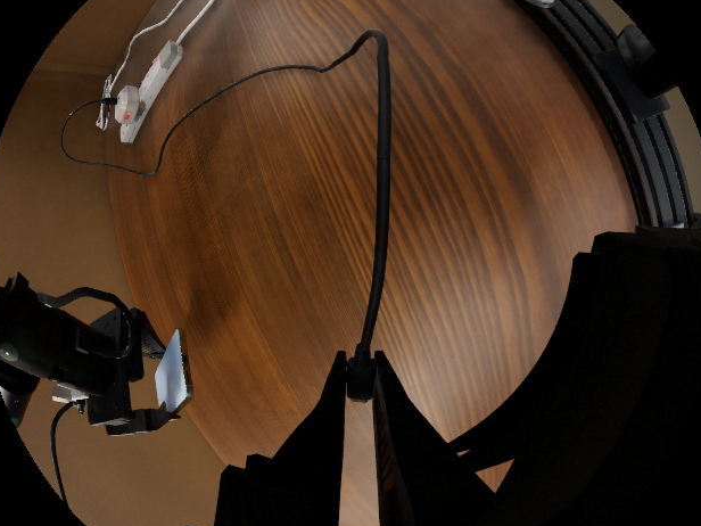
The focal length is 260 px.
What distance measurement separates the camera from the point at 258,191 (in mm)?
219

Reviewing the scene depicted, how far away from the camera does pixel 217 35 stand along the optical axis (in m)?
0.21

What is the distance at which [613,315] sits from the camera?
0.01 meters

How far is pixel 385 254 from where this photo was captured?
73 millimetres

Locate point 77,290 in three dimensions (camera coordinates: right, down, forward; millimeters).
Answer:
(-163, 16, 90)

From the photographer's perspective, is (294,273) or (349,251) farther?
(294,273)

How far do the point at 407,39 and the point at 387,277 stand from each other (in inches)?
7.45

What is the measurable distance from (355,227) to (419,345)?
103 mm

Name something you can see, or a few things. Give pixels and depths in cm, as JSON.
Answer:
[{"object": "phone", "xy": [175, 363], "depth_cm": 19.2}, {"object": "white charger adapter", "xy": [124, 99], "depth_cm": 23.3}, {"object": "black charger cable", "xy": [382, 72], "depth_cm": 6.0}, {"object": "white power strip", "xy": [171, 57], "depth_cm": 22.5}]

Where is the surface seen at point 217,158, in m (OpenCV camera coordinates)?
(-0.141, -0.111, 0.233)

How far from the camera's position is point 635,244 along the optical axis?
11 millimetres

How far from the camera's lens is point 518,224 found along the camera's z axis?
0.14 meters

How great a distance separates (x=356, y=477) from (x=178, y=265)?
1.219 feet

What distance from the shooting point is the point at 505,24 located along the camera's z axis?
0.355 feet

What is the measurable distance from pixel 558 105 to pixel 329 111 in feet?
0.57

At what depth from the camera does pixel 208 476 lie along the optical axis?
1.233ft

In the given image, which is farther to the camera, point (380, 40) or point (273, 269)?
point (273, 269)

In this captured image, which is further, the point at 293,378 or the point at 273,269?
the point at 293,378
